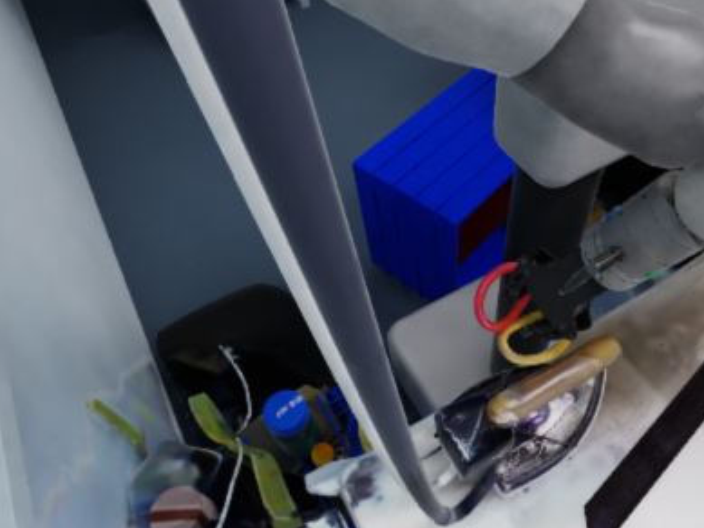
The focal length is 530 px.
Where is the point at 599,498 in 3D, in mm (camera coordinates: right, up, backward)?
(299, -282, -574)

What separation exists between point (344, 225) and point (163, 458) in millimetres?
999

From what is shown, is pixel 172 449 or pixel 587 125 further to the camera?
pixel 172 449

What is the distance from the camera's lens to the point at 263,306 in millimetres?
1713

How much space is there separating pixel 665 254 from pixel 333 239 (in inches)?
11.45

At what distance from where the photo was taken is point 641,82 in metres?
0.241

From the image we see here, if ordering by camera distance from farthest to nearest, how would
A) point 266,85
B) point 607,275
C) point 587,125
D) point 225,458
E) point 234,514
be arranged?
1. point 225,458
2. point 234,514
3. point 607,275
4. point 587,125
5. point 266,85

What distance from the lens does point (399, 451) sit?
0.903ft

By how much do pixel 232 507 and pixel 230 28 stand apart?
91.4cm

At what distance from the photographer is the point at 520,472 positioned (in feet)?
1.948

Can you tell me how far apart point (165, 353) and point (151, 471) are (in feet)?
2.450

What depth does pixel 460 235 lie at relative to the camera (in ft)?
5.993

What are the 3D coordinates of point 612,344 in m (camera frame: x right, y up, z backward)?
(0.309, -0.095, -0.582)

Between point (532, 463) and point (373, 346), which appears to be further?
point (532, 463)

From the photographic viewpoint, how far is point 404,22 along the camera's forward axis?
0.746ft

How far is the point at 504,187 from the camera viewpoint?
1941 mm

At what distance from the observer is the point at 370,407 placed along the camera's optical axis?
0.743 ft

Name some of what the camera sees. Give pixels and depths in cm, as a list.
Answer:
- clothes iron (522, 438): 60.5 cm
- dark fabric strip (674, 422): 61.4 cm
